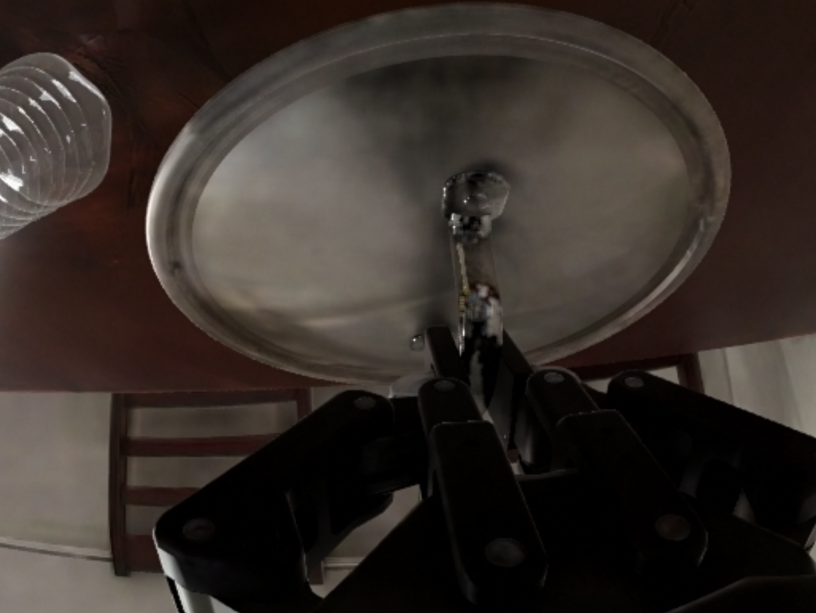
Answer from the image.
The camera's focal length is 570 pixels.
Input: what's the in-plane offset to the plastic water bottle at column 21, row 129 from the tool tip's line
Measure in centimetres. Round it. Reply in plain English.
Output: Move 15 cm left and 7 cm up.
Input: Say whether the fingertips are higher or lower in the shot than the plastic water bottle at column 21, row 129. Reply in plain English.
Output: The fingertips are lower in the shot.
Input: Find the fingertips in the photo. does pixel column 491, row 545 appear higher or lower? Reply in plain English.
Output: Pixel column 491, row 545 is lower in the photo.
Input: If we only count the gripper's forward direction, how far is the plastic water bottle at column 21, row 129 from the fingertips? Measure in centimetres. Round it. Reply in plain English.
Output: About 3 cm.
